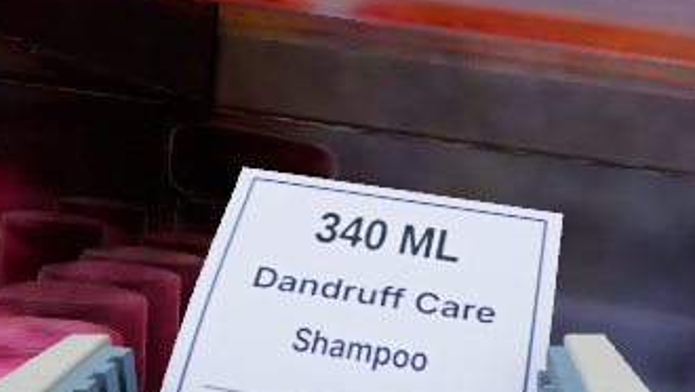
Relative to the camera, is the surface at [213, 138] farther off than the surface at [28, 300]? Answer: yep
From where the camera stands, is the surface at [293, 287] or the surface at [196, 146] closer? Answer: the surface at [293, 287]
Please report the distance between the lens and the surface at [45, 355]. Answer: 7.9cm
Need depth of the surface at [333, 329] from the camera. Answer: 8.6cm
